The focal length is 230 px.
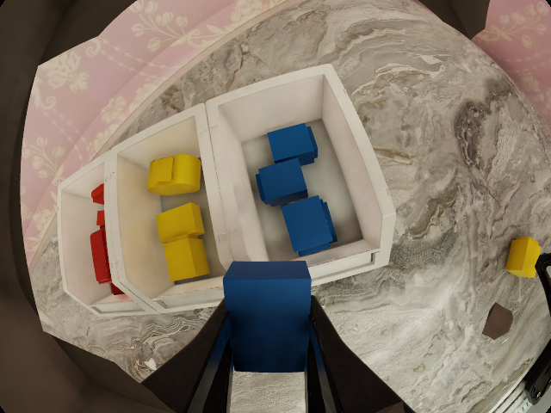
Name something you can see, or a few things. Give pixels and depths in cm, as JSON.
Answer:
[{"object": "blue toy brick", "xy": [258, 312], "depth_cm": 8.2}, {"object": "yellow toy brick", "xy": [194, 260], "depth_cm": 21.6}]

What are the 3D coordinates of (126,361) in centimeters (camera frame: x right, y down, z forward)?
(-21.8, 22.8, 24.2)

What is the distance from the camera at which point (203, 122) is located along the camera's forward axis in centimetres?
18.6

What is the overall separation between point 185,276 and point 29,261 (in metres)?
0.503

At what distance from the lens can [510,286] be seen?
175 mm

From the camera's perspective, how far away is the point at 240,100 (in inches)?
7.46

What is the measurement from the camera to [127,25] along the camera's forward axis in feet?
0.667

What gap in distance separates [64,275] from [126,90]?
28.3 centimetres

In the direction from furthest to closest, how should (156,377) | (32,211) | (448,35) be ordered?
(32,211), (448,35), (156,377)

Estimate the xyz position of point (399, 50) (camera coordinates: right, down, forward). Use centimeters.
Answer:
(17.9, -22.7, 25.4)

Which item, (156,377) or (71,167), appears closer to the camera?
(156,377)

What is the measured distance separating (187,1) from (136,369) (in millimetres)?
536

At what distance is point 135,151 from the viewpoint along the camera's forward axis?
0.211 meters

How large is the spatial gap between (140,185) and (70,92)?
0.646 ft

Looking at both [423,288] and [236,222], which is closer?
[236,222]

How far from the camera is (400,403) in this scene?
1.0 centimetres

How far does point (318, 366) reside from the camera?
0.198ft

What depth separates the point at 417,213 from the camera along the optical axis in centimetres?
21.8
